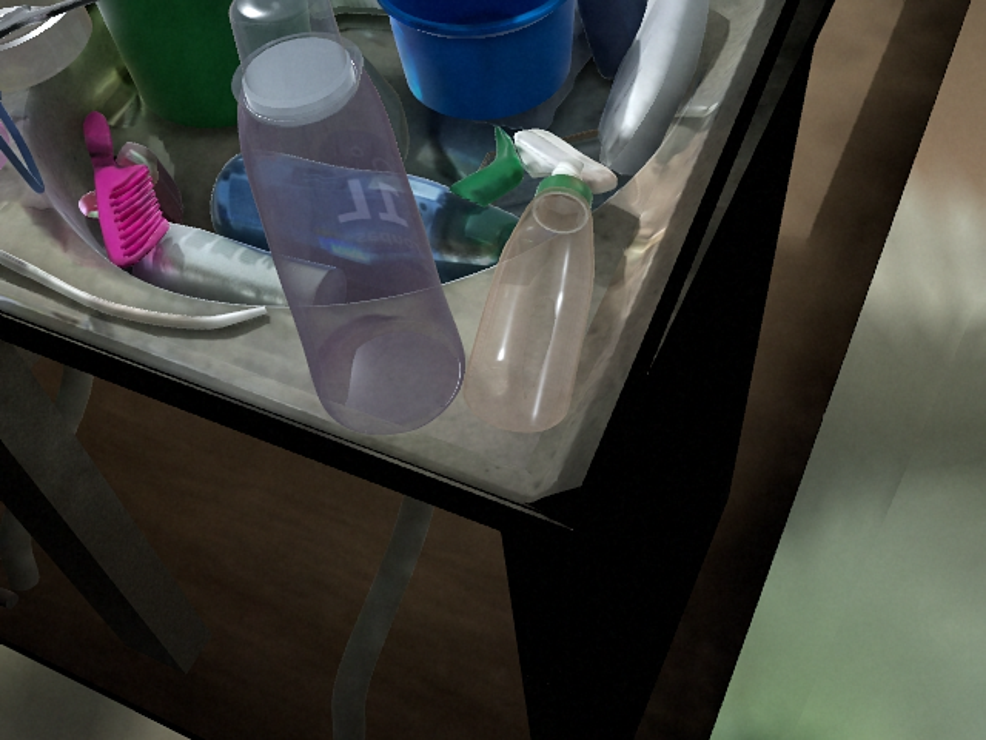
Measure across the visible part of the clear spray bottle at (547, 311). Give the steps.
Real size ≈ 5.9 cm
Edge pixels: (486, 296), (586, 321)
Size in pixels = √((586 - 486)² + (321 - 296)²) = 103 px
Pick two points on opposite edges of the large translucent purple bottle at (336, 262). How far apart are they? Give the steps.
Real size ≈ 7.8 cm
Edge pixels: (280, 281), (426, 234)
Size in pixels = √((426 - 280)² + (281 - 234)²) = 153 px
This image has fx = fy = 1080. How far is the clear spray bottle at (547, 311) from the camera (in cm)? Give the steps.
Distance from the camera = focal length · real size / size in pixels = 1080 · 5.9 / 103 = 61.9 cm
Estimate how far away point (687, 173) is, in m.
0.708
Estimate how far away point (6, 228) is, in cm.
76.0
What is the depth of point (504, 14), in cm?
92.4
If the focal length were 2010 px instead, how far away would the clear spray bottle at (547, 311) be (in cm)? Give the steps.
Distance from the camera = focal length · real size / size in pixels = 2010 · 5.9 / 103 = 115.1 cm
